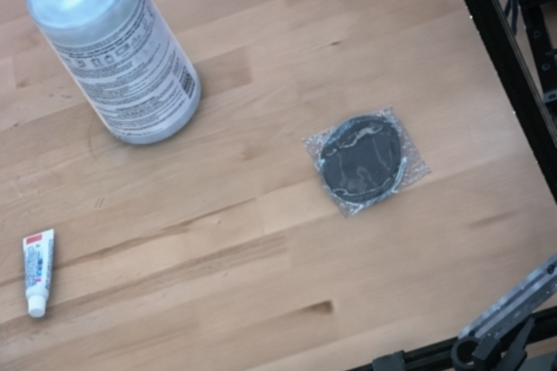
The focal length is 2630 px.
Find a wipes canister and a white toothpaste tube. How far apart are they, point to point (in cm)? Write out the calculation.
Wipes canister: at (143, 79), depth ≈ 258.7 cm
White toothpaste tube: at (33, 268), depth ≈ 261.7 cm
Difference across the image ≈ 21.7 cm
Depth difference = 261.7 - 258.7 = 3.0 cm
Straight-line distance = √(difference across the image² + depth difference²) = √(21.7² + 3.0²) = 21.9 cm
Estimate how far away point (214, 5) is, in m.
2.740
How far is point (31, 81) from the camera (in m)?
2.772
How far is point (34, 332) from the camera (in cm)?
259.3
